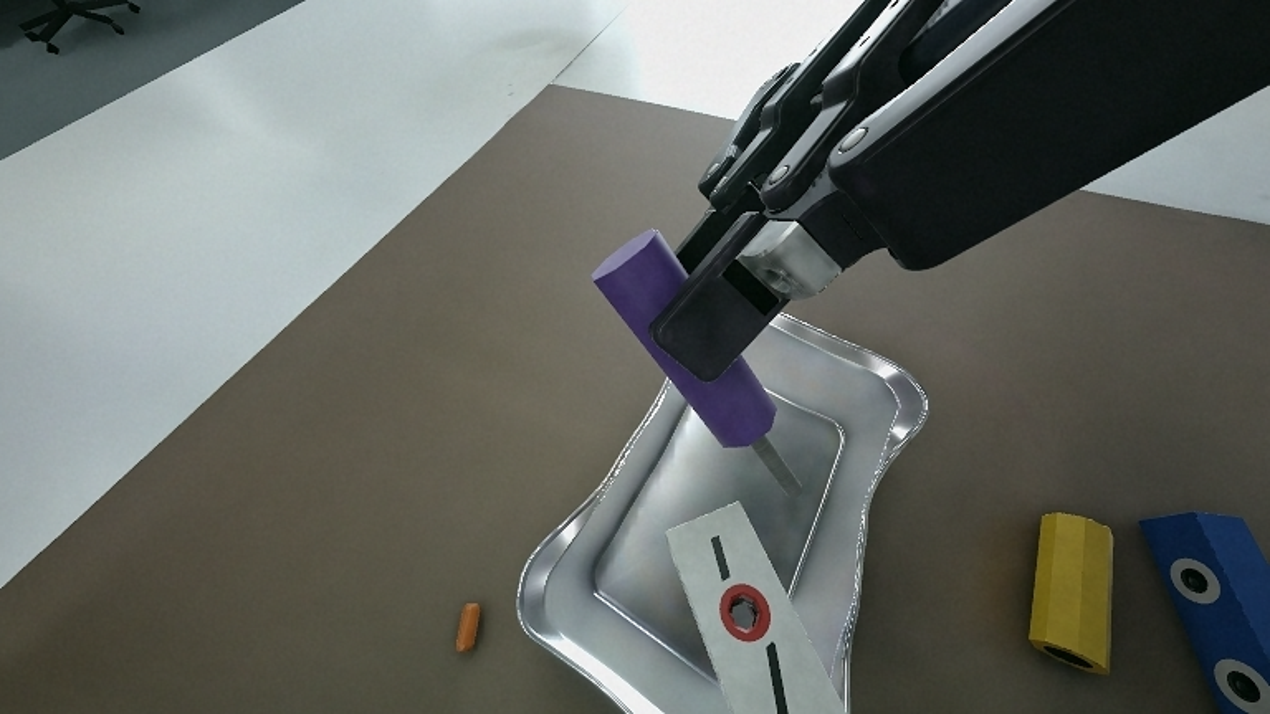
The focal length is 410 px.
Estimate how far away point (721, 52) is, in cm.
56.0
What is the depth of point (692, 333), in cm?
9.8
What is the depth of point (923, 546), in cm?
24.2
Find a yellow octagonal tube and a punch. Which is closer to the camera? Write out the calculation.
Yellow octagonal tube: at (1067, 551), depth: about 21.7 cm
Punch: at (637, 288), depth: about 9.7 cm
Depths: 9.7 < 21.7
Closer: punch
